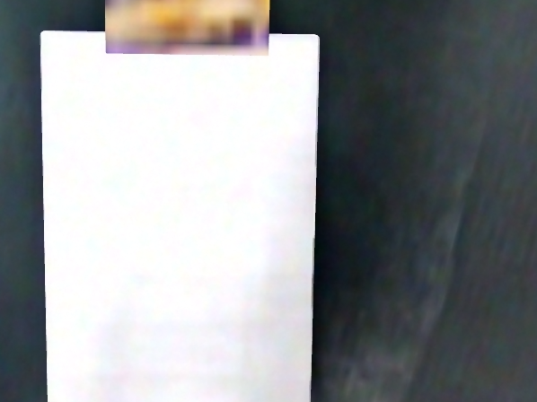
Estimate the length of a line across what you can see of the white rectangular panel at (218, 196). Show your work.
Physical span ≈ 4.1 cm
Edge pixels: (43, 194), (315, 198)
Span in the image = √((315 - 43)² + (198 - 194)²) = 272 px
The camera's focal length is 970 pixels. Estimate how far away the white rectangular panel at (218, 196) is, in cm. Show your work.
Depth = focal length × physical span / span in the image = 970 × 4.1 / 272 = 14.6 cm
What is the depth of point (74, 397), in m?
0.153
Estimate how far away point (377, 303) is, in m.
0.153
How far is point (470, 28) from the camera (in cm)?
14.6
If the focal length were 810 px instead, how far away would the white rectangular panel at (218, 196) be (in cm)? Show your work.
Depth = focal length × physical span / span in the image = 810 × 4.1 / 272 = 12.2 cm
